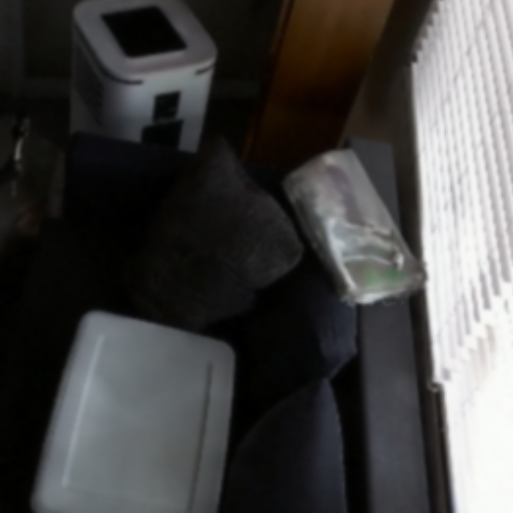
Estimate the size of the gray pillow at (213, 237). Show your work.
True size: about 47.5 cm
Edges: (137, 311), (263, 190)
Size in the image = sqrt((263 - 137)^2 + (311 - 190)^2) = 175 px
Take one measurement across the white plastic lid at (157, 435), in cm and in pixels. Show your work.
True size: about 42.5 cm
Edges: (50, 412), (226, 451)
Size in the image = sqrt((226 - 50)^2 + (451 - 412)^2) = 180 px
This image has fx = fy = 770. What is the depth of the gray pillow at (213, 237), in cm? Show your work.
Distance = focal length * true size / size in the image = 770 * 47.5 / 175 = 209.0 cm
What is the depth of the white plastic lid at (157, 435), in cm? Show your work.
Distance = focal length * true size / size in the image = 770 * 42.5 / 180 = 181.8 cm
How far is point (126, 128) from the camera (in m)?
2.403
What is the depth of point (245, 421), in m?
2.040
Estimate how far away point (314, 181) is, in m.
1.994
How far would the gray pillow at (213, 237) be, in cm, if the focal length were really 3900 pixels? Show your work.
Distance = focal length * true size / size in the image = 3900 * 47.5 / 175 = 1058.6 cm
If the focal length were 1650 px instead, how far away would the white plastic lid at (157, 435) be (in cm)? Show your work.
Distance = focal length * true size / size in the image = 1650 * 42.5 / 180 = 389.6 cm
